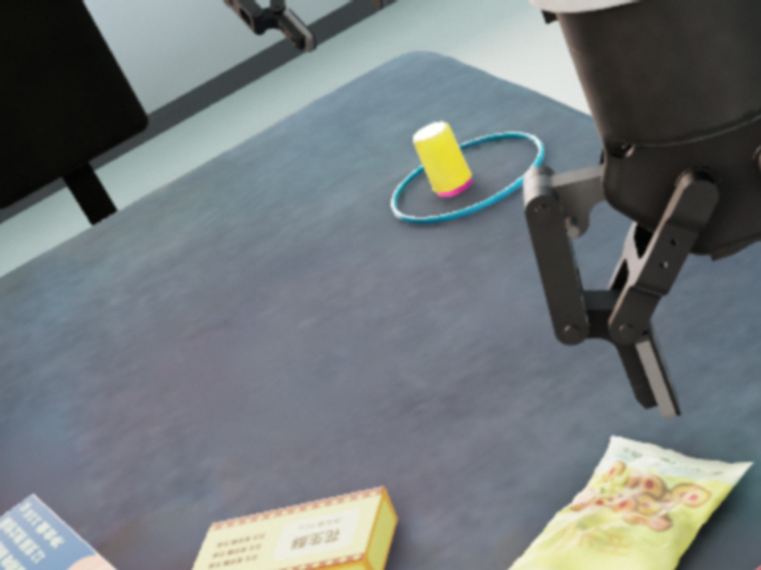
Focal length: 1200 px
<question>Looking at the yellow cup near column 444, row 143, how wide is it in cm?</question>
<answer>3.4 centimetres</answer>
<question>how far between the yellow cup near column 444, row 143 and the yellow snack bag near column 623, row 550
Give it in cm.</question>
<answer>52.6 centimetres</answer>
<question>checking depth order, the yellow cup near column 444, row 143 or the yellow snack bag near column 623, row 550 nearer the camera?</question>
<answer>the yellow snack bag</answer>
